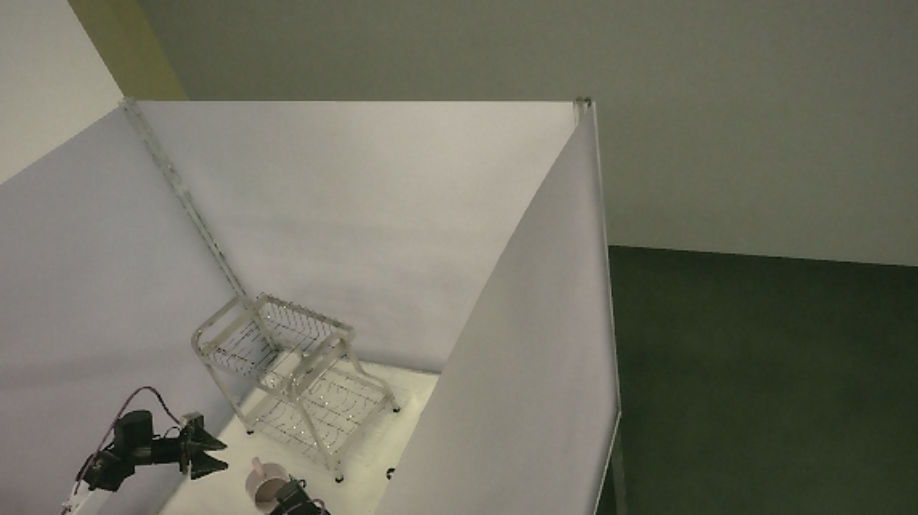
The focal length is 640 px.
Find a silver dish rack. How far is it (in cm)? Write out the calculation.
Location: (345, 345)
Endpoints: (216, 312), (362, 431)
Size in pixels = √((362 - 216)² + (431 - 312)²) = 188 px
Real size ≈ 52.0 cm
Distance from the camera = focal length × real size / size in pixels = 640 × 52.0 / 188 = 177.0 cm
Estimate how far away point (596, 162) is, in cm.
134.4
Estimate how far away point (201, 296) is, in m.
1.976
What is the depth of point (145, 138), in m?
1.716
